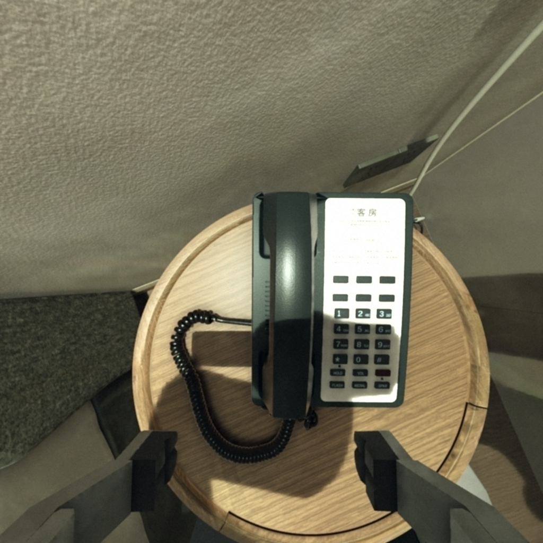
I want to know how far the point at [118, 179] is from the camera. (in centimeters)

20 centimeters or so.

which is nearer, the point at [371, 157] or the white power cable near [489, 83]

Looks like the white power cable near [489, 83].

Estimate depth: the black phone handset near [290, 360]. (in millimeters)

It's roughly 159 millimeters from the lens.

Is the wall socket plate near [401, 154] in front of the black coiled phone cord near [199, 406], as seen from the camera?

no

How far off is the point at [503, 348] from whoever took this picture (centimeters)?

68 centimeters or so.

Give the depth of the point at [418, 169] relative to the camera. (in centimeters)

The point at [418, 169] sits about 63 centimeters away.

